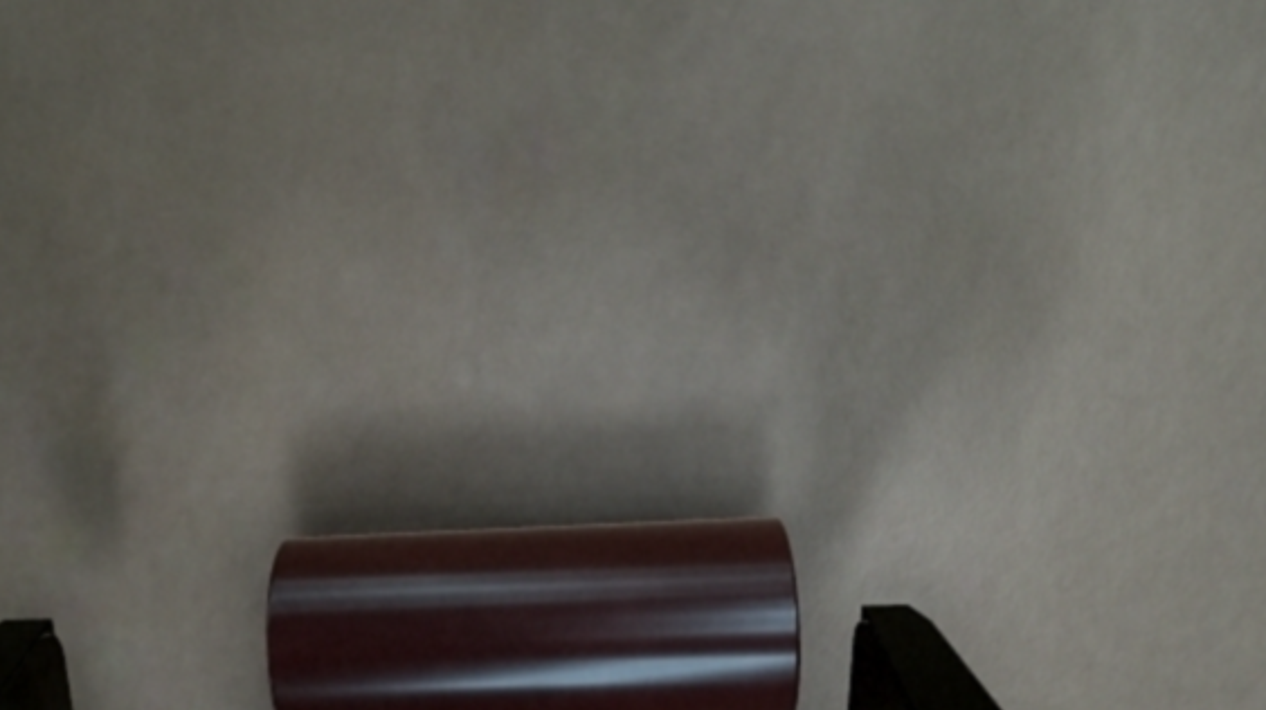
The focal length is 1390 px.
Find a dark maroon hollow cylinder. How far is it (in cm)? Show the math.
Position in the image: (450, 607)
Edge pixels: (268, 672), (800, 648)
Span in the image = √((800 - 268)² + (672 - 648)²) = 533 px
Physical span ≈ 6.1 cm
Depth = focal length × physical span / span in the image = 1390 × 6.1 / 533 = 15.9 cm
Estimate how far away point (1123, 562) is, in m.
0.186
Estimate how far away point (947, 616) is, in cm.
18.8
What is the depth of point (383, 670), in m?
0.158
